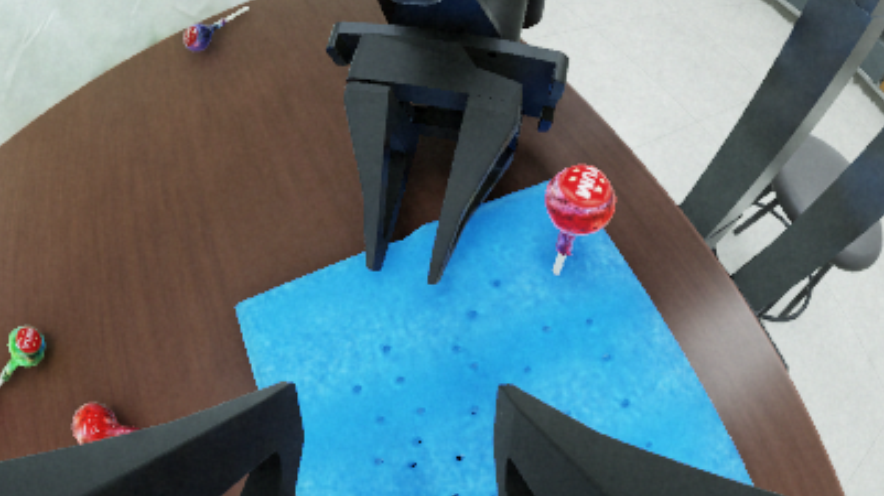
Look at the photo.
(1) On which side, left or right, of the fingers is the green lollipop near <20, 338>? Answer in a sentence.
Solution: With the gripper as reference, the green lollipop near <20, 338> sits to the left.
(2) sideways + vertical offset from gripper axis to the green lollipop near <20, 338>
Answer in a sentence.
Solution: In the gripper's frame, pointing the fingers straight at the green lollipop near <20, 338> calls for a shift of 0.239 metres to the left and 0.043 metres down.
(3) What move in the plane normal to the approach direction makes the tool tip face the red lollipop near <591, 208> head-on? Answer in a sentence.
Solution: For a straight-on approach to the red lollipop near <591, 208>, shift the end effector 0.061 metres to the right and 0.028 metres up.
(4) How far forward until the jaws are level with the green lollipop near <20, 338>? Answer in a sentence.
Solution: The forward distance from the fingertips along the gripper's axis to the green lollipop near <20, 338> is 0.091 metres.
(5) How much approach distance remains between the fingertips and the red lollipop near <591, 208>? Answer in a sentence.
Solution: Along the gripper's pointing direction, the red lollipop near <591, 208> lies ahead of the fingertips by 0.071 metres.
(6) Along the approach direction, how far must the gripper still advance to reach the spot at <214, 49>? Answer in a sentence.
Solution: Measured along the approach axis, the fingertips are short of the spot at <214, 49> by 0.299 metres.
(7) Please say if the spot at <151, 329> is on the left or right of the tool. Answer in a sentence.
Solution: To center on the spot at <151, 329>, the arm must translate left.
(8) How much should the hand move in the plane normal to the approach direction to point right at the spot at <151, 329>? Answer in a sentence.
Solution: To center the spot at <151, 329> on the tool axis, the gripper moves 0.148 metres to the left and 0.045 metres down.
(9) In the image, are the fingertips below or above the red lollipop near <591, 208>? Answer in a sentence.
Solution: In the image, the fingertips are below the red lollipop near <591, 208>.
